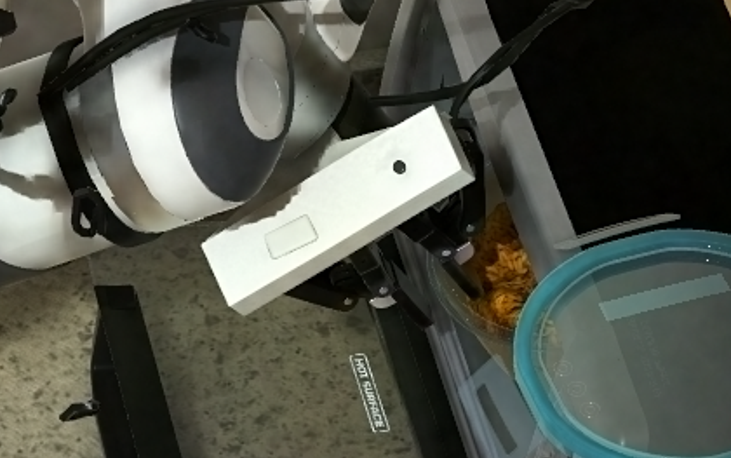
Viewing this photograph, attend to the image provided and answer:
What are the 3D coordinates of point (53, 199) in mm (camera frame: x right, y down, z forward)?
(-144, -14, 1811)

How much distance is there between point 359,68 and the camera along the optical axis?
2.205m

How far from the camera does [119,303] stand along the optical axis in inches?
83.77

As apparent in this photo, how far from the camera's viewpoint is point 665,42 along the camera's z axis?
2.053m

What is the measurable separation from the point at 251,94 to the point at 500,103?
0.244 meters

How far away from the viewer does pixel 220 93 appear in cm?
178.7

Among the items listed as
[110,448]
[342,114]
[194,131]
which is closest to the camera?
[194,131]

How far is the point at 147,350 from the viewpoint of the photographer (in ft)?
6.914

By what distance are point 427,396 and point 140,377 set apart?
6.10 inches

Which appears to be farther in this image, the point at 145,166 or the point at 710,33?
the point at 710,33

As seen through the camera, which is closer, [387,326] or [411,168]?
[411,168]

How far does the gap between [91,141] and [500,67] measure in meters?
0.222

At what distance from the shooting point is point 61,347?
86.27 inches

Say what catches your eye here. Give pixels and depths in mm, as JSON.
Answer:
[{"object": "plastic container lid", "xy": [677, 415], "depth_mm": 1847}]

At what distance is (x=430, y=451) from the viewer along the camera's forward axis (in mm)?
2084

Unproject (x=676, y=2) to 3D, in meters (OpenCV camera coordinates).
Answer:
(0.164, -0.119, 2.075)

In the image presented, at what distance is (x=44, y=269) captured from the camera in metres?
1.861

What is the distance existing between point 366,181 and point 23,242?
17.2cm
